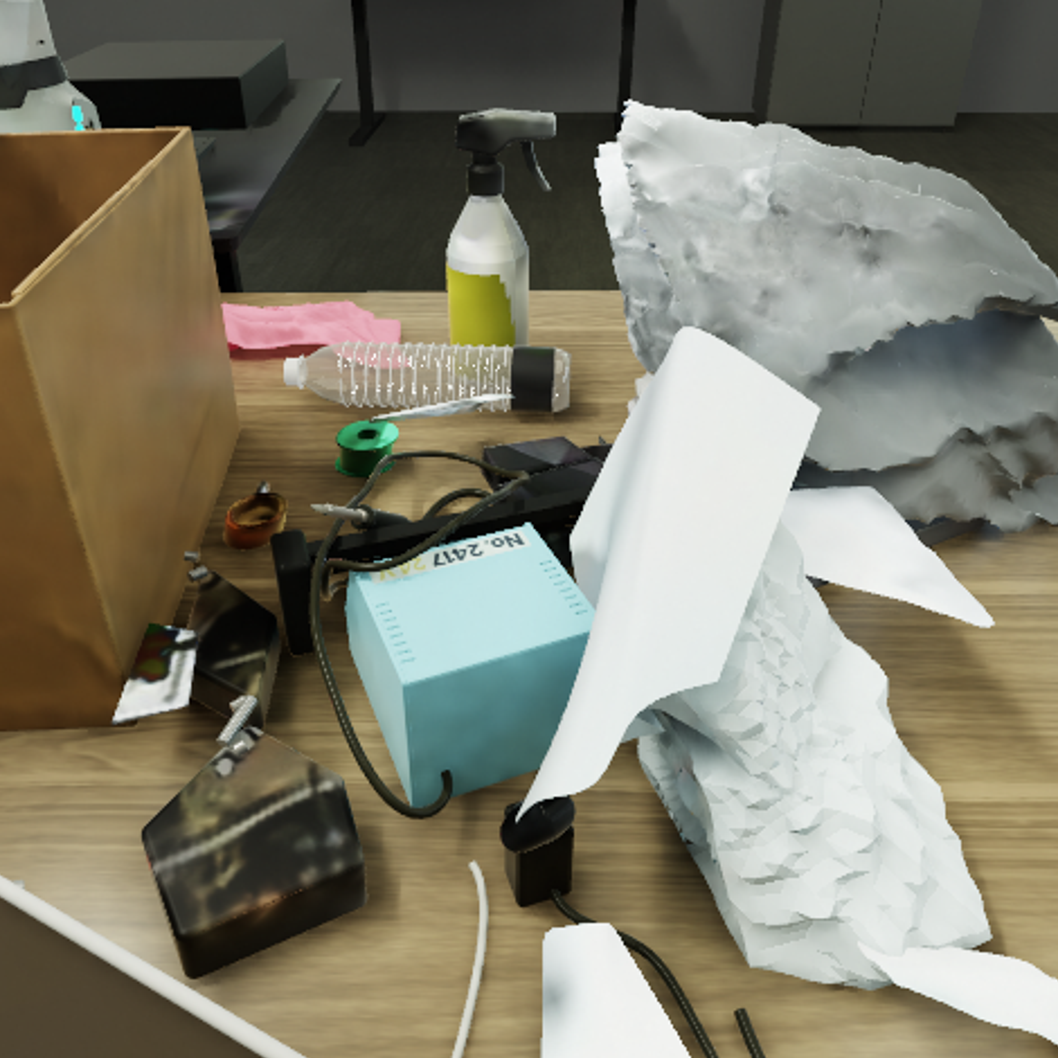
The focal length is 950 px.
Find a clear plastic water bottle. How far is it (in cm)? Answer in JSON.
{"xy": [503, 374], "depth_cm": 84.3}
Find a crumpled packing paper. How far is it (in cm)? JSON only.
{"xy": [757, 820], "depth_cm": 42.5}
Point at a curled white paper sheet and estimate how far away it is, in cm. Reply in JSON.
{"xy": [687, 572], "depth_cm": 43.6}
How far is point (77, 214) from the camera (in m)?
0.74
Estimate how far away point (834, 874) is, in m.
0.41
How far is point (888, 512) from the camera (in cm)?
57.7
